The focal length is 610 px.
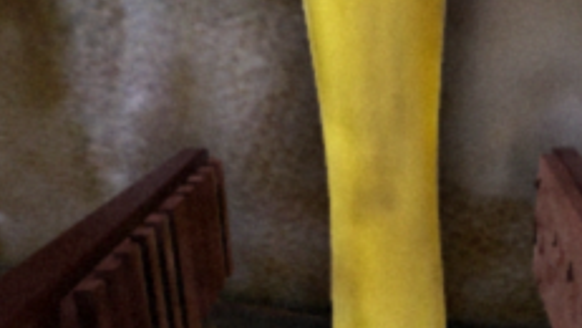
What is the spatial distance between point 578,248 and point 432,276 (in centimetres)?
3.5

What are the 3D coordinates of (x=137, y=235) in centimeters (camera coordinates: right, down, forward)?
(-1.7, 0.8, 7.6)

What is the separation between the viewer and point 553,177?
82 mm

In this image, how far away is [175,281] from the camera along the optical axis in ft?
0.275

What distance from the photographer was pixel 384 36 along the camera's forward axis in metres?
0.081

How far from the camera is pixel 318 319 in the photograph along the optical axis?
0.426ft

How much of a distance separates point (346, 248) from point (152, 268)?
0.033 m

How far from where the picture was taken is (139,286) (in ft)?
0.243

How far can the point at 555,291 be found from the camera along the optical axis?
79mm

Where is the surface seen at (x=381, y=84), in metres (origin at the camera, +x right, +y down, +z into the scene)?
(0.013, -0.011, 0.084)

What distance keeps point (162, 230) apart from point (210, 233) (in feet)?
0.056

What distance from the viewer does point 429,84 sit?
85 millimetres

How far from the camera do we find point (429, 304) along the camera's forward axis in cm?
10.2

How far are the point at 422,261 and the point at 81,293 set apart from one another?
5.3 centimetres

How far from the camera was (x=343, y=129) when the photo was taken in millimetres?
90

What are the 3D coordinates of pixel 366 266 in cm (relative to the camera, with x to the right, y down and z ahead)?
(1.3, 1.7, 9.9)
